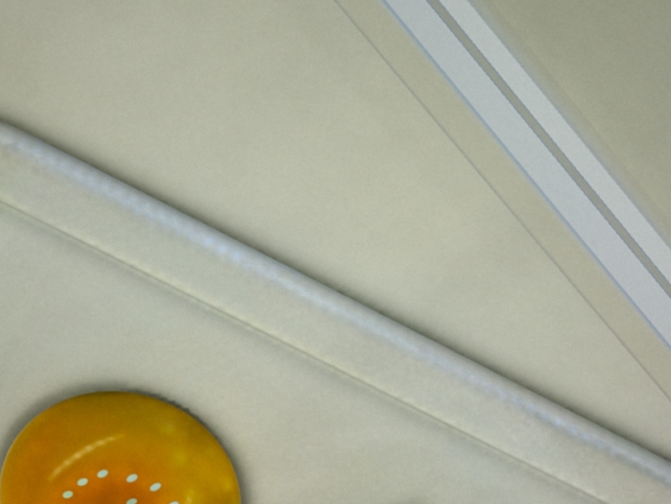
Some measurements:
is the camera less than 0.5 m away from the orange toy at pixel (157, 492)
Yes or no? Yes
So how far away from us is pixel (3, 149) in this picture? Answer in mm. 290 mm
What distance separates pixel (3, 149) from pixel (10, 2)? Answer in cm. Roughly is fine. 4 cm
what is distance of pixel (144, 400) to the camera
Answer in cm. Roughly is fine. 31 cm
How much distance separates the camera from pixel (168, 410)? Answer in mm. 308 mm
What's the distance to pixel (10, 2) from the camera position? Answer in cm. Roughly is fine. 29 cm
